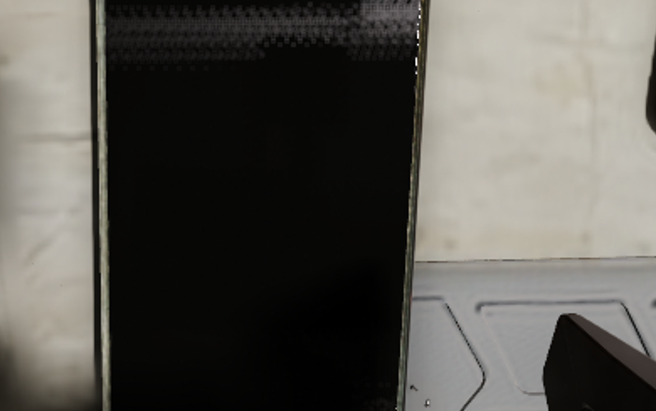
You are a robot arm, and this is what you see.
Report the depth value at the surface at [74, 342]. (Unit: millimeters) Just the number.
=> 196
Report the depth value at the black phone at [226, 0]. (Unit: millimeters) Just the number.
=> 171
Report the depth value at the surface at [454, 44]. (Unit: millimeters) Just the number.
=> 187
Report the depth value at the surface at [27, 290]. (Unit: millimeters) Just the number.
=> 193
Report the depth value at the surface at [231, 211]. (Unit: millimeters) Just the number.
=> 178
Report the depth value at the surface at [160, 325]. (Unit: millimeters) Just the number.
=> 182
